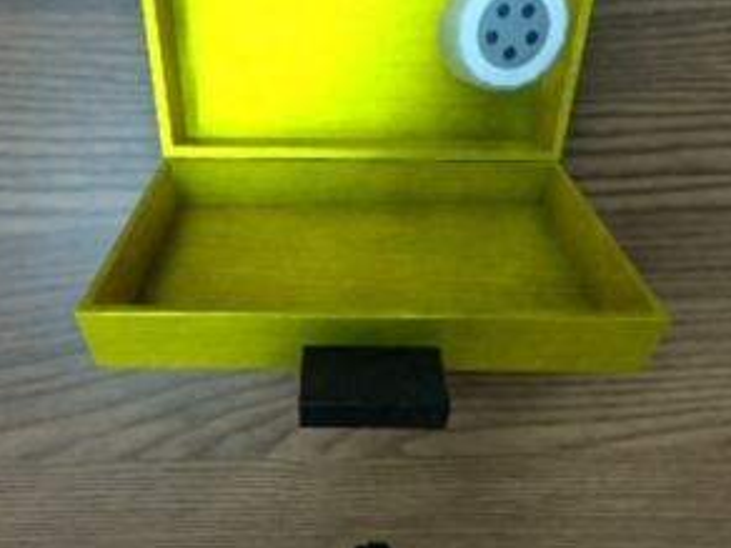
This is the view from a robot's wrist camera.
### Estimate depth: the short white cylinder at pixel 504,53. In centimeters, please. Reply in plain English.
Close to 14.3 centimetres.

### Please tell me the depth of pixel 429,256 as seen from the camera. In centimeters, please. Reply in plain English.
14.9 centimetres, roughly.

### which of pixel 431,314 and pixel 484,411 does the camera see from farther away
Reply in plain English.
Pixel 484,411, it's more distant.

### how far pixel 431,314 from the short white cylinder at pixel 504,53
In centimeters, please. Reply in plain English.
Straight line: 7.9 centimetres.

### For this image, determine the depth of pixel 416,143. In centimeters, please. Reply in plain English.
The camera is 17.3 centimetres from pixel 416,143.

